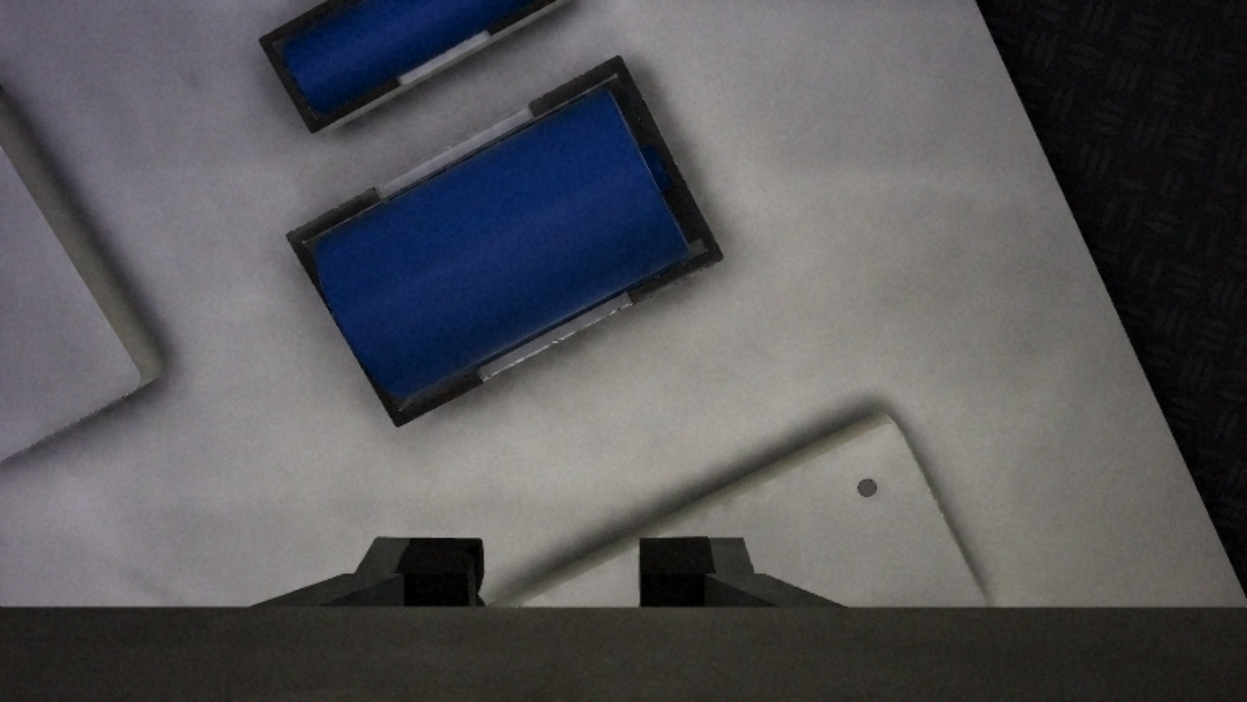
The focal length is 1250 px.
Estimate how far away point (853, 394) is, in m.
0.24
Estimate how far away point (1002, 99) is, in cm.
23.3
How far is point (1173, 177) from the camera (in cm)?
24.2
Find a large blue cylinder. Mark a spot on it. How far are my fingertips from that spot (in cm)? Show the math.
Where the fingertips would meet: at (562, 585), depth ≈ 17.8 cm
Large blue cylinder: at (523, 203), depth ≈ 20.6 cm
Forward = object depth − fingertip depth = 20.6 − 17.8 = 2.8 cm
Right of the fingertips ≈ -0.8 cm
Down from the fingertips ≈ -5.7 cm
Distance = √(forward² + right² + down²) = √(2.8² + (-0.8)² + (-5.7)²) = 6.4 cm
